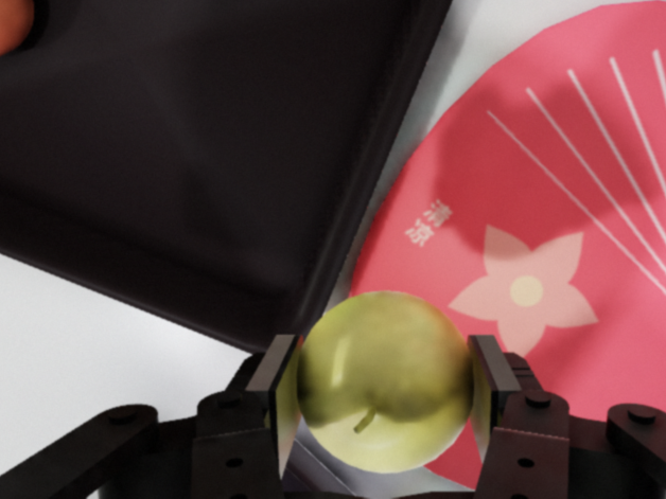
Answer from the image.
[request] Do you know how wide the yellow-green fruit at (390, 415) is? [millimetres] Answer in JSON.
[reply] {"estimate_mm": 44}
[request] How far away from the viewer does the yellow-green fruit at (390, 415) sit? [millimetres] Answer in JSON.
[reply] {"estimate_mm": 137}
